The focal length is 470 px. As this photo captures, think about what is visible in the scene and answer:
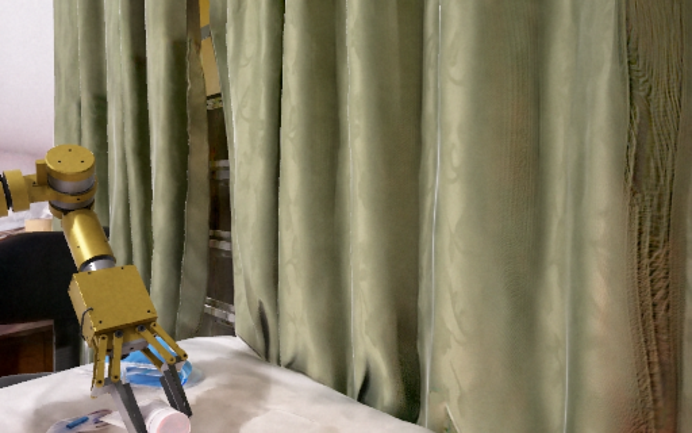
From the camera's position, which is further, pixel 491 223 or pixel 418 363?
pixel 418 363

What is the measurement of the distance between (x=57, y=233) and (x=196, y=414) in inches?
34.91

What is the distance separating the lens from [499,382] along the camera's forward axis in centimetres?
60.4

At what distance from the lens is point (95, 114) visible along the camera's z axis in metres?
1.304

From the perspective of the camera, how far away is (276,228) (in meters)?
0.843

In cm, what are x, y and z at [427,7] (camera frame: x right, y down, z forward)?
(11.5, -29.5, 66.9)

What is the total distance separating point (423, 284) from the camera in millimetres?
717

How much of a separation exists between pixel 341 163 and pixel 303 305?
0.824ft

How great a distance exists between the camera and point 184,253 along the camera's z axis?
3.406ft

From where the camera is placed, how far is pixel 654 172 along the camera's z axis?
0.467m

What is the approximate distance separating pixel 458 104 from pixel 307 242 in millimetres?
343

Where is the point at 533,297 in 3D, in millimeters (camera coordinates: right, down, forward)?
(233, 100, 591)

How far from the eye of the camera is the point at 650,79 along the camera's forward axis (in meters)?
0.456

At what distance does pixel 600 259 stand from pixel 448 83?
26.9 centimetres

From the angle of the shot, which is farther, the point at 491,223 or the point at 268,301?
the point at 268,301

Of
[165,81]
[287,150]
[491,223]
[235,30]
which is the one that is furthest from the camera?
[165,81]

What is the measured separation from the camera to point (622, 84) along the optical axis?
44.3 centimetres
